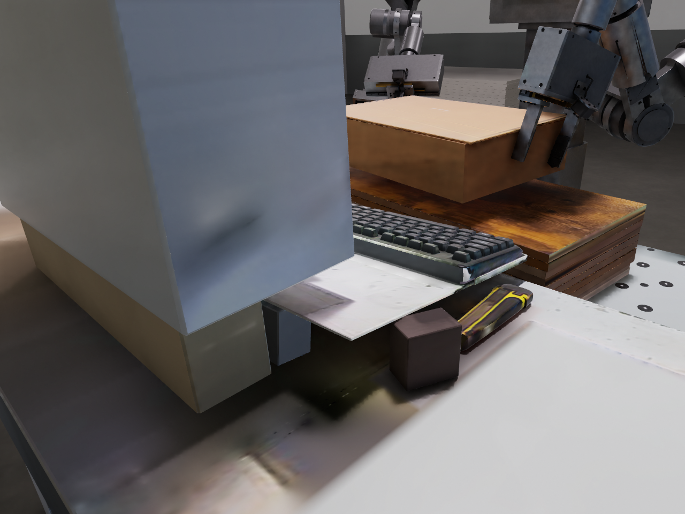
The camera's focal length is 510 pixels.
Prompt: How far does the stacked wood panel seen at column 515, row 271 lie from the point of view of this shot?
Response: 0.707 m

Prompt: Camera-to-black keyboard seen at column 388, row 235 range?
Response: 0.579 m

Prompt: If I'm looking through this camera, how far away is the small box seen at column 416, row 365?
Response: 0.421 m

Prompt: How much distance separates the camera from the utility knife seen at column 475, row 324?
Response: 0.492 m

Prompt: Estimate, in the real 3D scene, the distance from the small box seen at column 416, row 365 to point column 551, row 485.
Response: 0.129 m

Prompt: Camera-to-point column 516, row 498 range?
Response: 0.330 m

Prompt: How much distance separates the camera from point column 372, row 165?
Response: 0.862 m

